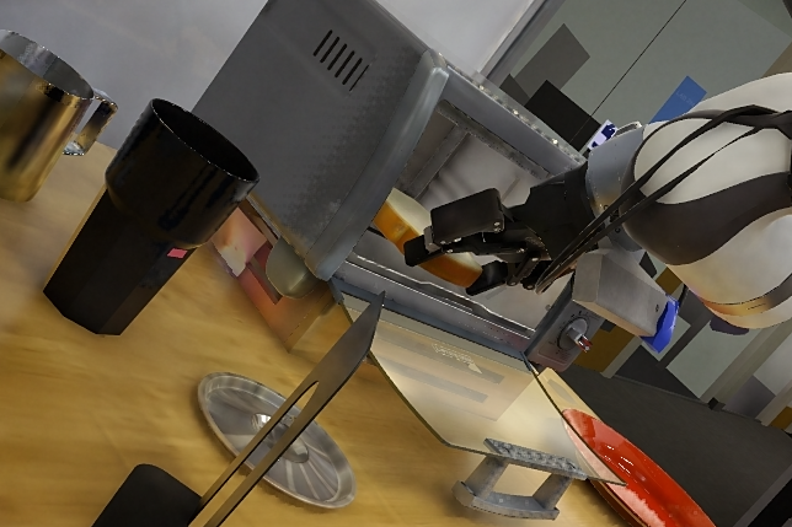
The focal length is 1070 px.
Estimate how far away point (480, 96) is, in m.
0.802
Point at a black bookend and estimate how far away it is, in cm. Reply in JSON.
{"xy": [150, 526], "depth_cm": 51.2}
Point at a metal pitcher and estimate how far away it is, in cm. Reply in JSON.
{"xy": [48, 97], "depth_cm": 66.5}
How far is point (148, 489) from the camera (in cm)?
53.5
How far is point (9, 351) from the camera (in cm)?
55.1
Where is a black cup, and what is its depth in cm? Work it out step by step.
Pixel: (181, 197)
Edges: (85, 327), (212, 127)
Span in the image = sqrt((212 - 85)**2 + (327 - 127)**2) = 237 px
True span ~ 14.3 cm
Distance from the camera = focal length * true span / span in the image = 1070 * 14.3 / 237 = 64.6 cm
